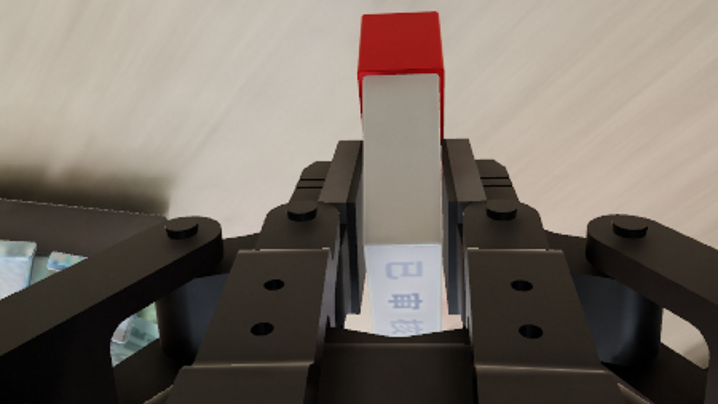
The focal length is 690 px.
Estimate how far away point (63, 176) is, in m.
0.256
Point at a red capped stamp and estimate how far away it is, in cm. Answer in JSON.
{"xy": [417, 120], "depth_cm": 13.2}
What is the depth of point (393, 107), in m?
0.136
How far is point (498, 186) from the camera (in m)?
0.134
